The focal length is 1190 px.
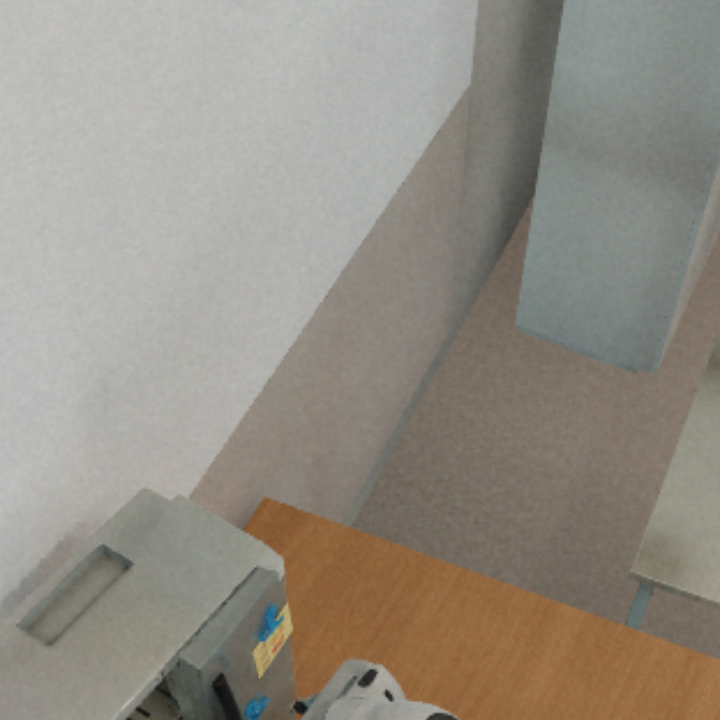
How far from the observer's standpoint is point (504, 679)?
6.645 feet

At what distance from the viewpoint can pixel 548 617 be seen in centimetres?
211.4

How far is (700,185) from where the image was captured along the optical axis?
301.3 cm

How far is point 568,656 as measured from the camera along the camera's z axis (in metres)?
2.057

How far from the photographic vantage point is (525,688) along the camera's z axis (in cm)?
201.2

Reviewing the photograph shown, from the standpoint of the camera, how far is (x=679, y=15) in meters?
2.764

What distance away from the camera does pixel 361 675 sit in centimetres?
151.9
